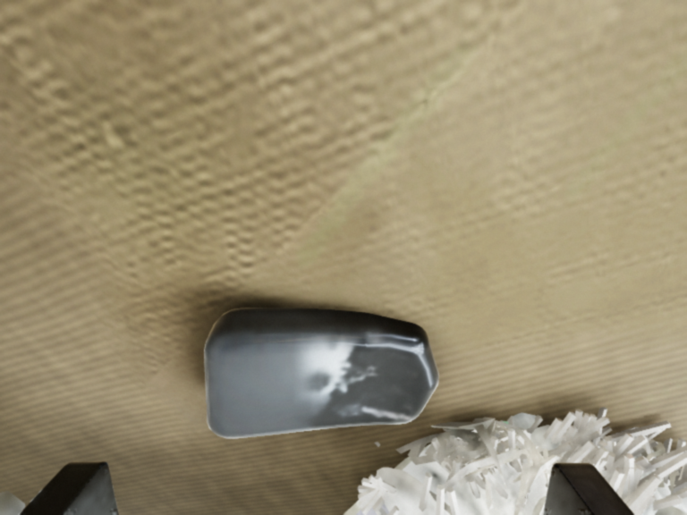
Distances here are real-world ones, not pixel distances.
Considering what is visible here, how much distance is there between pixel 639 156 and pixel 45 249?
0.158 m

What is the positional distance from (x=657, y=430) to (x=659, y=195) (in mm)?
96

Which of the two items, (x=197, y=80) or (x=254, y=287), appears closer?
(x=197, y=80)

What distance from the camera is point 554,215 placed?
0.089m

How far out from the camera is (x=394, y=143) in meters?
0.081

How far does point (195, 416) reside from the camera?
0.142 meters

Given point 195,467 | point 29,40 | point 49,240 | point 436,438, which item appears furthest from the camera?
point 195,467

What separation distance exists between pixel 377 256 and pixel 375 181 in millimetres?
22

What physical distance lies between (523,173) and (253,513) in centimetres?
20.7

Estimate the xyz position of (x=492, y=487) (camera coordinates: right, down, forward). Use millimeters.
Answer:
(52, 80, 121)

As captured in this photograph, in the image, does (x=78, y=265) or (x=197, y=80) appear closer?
(x=197, y=80)

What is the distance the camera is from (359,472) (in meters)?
0.156

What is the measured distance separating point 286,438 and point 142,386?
6.0cm

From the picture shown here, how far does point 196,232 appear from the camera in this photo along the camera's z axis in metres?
0.096

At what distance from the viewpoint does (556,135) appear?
79mm

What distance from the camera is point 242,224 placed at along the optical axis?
9.4cm

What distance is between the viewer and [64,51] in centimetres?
7.5

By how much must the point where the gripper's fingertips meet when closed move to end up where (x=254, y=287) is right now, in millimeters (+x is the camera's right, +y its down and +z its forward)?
(-24, -36, 21)

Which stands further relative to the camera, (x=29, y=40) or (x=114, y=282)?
(x=114, y=282)

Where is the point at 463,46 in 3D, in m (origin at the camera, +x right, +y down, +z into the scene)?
(0.024, -0.043, 0.071)

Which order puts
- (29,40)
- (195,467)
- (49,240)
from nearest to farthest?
(29,40)
(49,240)
(195,467)

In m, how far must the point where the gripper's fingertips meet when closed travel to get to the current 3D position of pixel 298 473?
0.096

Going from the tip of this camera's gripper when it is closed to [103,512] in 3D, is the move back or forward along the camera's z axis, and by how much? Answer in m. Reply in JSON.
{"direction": "back", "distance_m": 0.017}

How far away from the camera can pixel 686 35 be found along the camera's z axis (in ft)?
0.228

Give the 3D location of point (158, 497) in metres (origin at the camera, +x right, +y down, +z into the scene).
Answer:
(-0.097, 0.127, 0.185)

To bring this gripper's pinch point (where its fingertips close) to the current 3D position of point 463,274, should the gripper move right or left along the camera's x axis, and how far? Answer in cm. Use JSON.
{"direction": "right", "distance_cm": 3.7}

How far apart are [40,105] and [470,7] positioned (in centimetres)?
9.6
